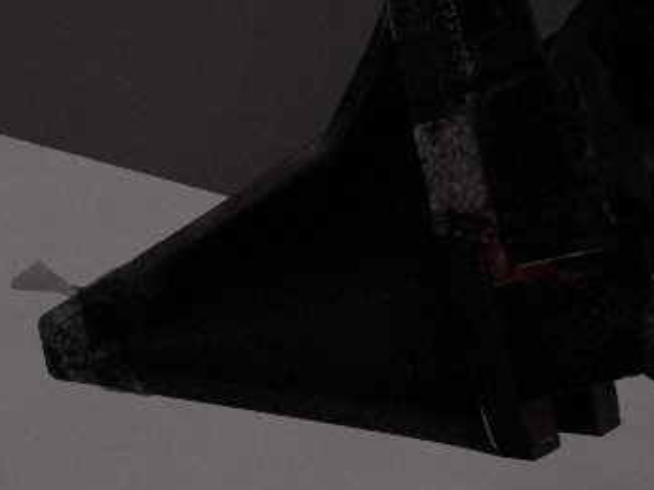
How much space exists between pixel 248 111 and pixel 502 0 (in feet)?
5.098

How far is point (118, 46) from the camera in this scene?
4.860ft

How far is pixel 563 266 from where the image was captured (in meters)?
0.196

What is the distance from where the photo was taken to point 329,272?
0.235m

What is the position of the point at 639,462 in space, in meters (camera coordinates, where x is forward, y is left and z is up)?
(0.457, -0.087, -0.061)

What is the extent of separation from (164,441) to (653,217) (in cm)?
24.5

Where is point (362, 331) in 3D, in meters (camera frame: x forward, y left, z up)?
(0.233, -0.005, -0.012)

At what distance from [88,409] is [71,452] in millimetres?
22

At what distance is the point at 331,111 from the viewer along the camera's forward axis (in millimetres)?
1947

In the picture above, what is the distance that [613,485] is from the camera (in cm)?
44.6

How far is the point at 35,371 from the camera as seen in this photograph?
0.475 m

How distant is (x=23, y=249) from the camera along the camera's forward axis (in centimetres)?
54.2

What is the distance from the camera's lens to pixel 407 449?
17.86 inches

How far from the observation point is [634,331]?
0.198m

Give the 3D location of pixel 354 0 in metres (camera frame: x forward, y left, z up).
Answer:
(1.920, -0.032, 0.282)

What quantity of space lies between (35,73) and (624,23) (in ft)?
3.932
